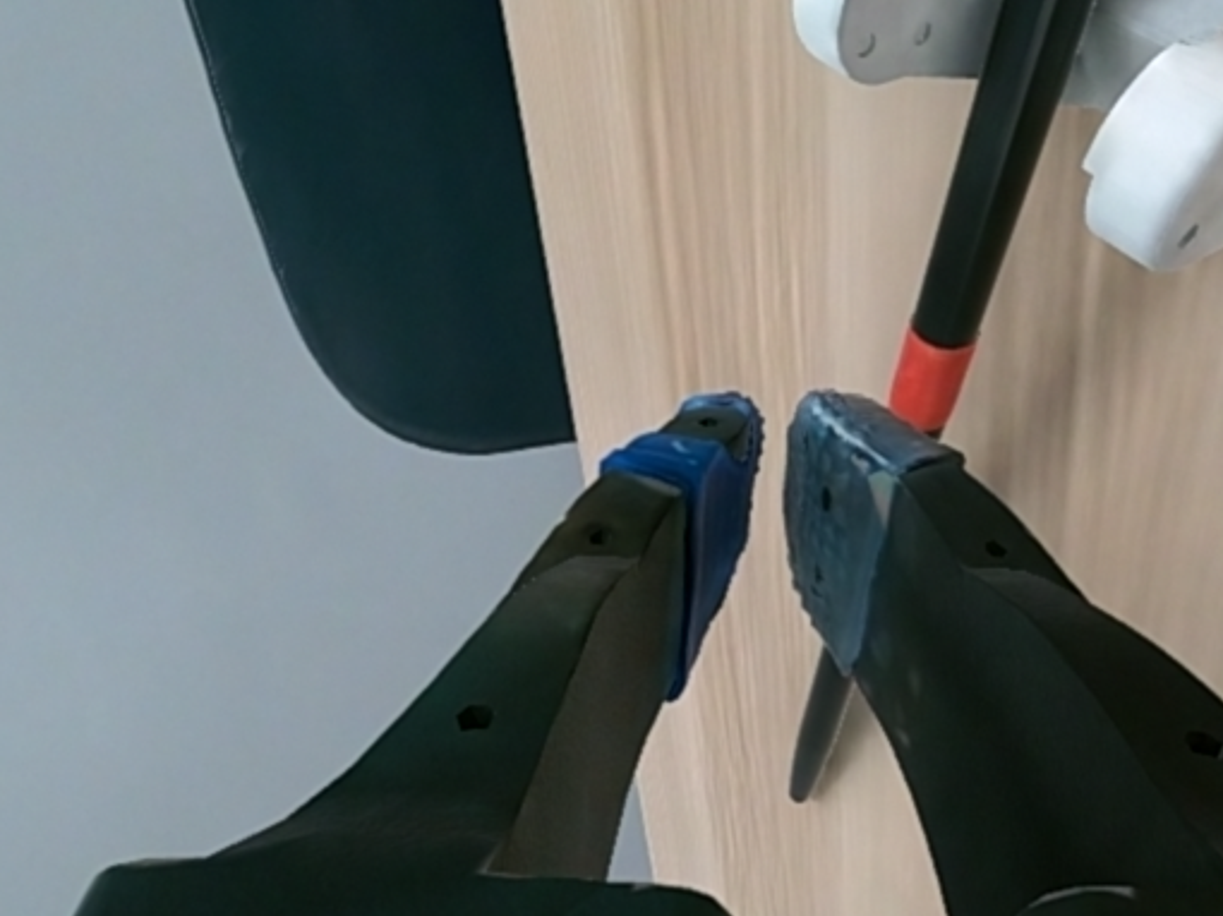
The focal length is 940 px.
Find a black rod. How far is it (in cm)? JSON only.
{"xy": [977, 212], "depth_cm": 13.9}
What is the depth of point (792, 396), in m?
0.252
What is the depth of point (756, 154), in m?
0.229
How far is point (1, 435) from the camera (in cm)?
76.1
